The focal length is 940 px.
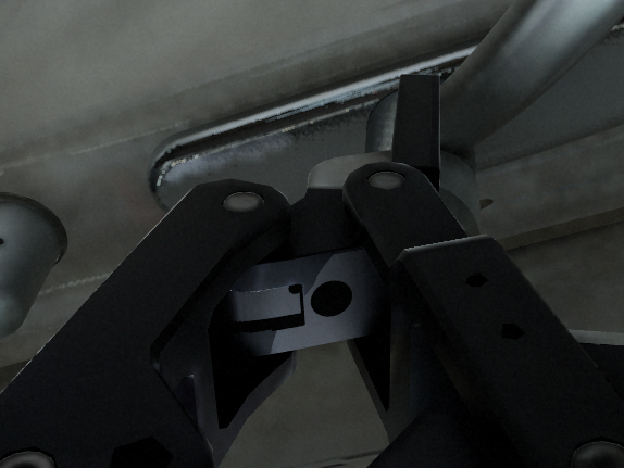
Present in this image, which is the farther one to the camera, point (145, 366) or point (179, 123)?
point (179, 123)

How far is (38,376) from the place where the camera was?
93mm

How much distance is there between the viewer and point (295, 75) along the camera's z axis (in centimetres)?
39.8

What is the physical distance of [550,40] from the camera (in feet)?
0.832

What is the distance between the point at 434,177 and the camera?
130 millimetres

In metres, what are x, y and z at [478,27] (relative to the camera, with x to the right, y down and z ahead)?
(0.068, -0.084, 0.374)

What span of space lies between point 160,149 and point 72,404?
33.8cm

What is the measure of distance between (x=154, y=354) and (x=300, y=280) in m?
0.030

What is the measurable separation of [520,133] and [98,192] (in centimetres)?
19.7

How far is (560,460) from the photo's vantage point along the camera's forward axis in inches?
2.94

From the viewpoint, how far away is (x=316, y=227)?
0.125m

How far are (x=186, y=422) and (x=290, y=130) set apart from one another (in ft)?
1.047

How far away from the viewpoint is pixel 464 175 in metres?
0.340

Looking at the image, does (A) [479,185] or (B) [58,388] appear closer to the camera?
(B) [58,388]

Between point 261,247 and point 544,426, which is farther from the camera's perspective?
point 261,247

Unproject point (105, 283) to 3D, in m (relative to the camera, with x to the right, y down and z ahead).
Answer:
(-0.022, 0.005, 0.106)

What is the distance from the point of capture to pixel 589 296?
43.6 cm
